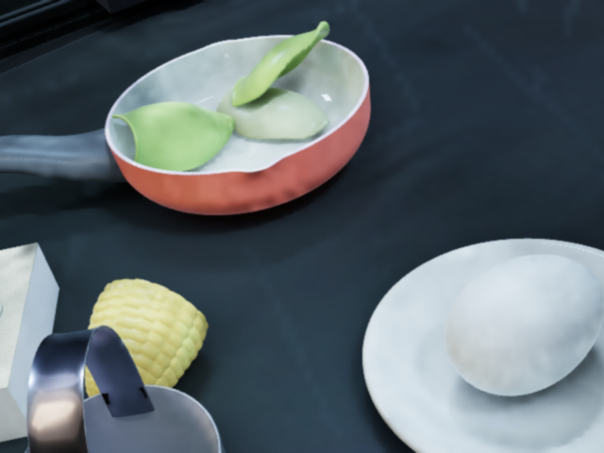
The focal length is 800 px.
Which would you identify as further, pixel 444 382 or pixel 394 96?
pixel 394 96

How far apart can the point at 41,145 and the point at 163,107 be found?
55 mm

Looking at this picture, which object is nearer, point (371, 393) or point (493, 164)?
point (371, 393)

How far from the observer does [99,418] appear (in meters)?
0.228

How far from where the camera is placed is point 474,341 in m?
0.219

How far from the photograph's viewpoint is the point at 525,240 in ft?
0.910

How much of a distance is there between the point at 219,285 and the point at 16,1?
1.269 feet

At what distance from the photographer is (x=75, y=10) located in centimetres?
52.4

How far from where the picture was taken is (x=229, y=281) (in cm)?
30.2

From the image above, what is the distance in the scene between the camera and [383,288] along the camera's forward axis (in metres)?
0.286

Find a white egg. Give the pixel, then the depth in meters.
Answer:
(557, 326), 0.216 meters

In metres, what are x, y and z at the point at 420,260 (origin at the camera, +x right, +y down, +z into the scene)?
(0.043, 0.013, 0.294)

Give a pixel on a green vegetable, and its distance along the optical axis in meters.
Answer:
[181,125], 0.350 meters

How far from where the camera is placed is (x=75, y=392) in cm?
17.2

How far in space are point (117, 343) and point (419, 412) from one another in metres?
0.088

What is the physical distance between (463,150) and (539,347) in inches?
5.71

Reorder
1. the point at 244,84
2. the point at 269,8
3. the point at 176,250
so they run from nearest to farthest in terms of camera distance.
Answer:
1. the point at 176,250
2. the point at 244,84
3. the point at 269,8

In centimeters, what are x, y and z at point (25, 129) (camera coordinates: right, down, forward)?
(-14.7, -5.1, 42.5)

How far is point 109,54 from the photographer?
484mm
